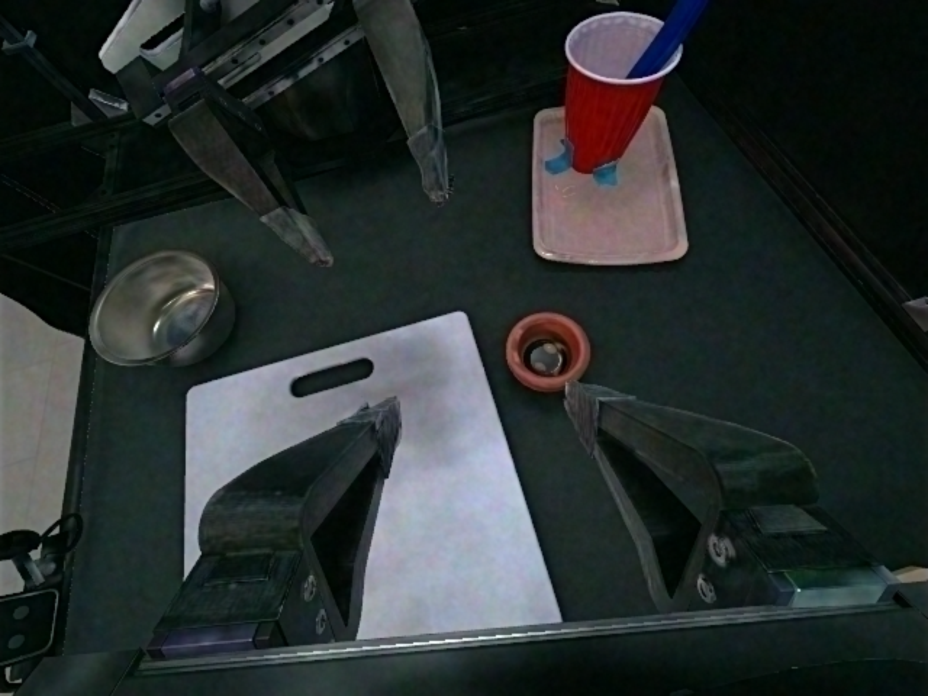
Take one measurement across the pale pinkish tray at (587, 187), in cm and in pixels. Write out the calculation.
Physical span ≈ 22.9 cm
Edge pixels: (603, 14), (611, 265)
Span in pixels = √((611 − 603)² + (265 − 14)²) = 251 px
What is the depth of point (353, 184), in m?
0.45
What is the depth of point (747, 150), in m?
0.41
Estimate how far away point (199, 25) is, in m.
0.16
